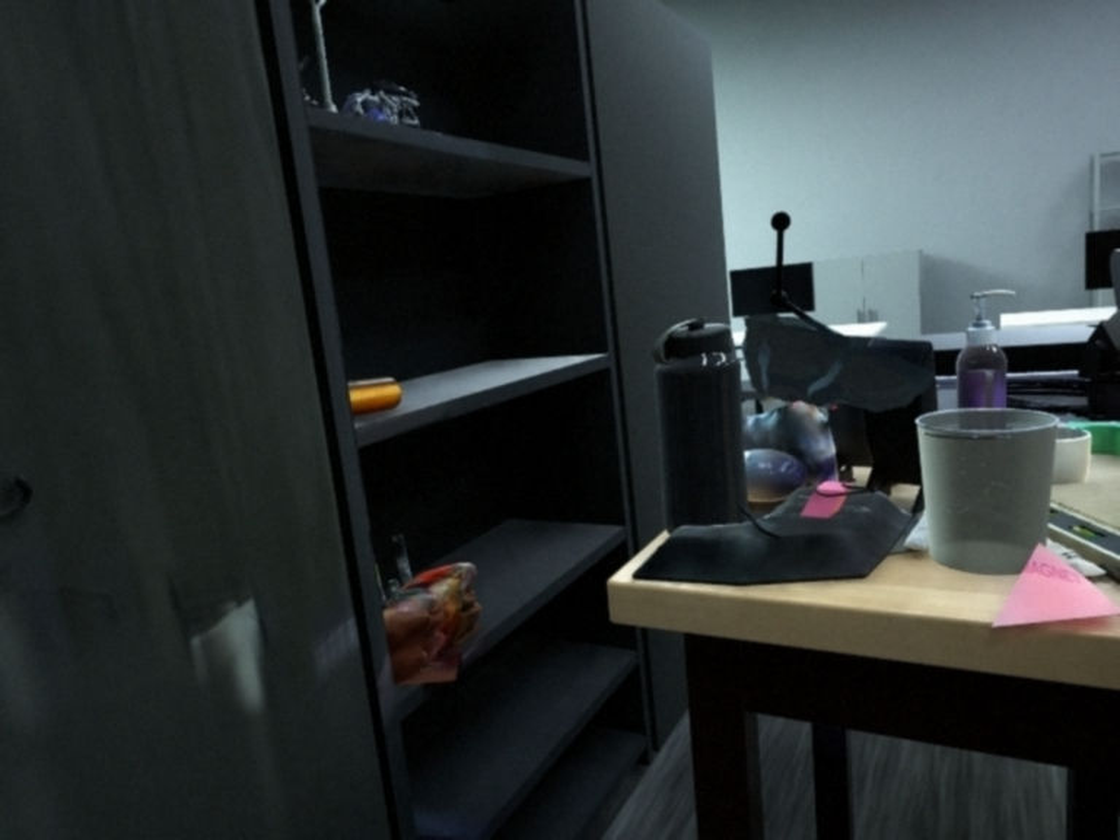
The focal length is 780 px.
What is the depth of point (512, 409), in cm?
201.4
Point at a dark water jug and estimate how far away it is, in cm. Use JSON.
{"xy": [715, 409], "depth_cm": 73.4}
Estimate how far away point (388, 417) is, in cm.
117.8
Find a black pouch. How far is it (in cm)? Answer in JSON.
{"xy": [861, 540], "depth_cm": 67.2}
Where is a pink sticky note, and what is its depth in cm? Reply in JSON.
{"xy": [1060, 592], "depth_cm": 55.4}
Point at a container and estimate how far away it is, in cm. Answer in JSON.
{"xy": [979, 493], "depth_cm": 60.4}
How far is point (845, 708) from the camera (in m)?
0.63
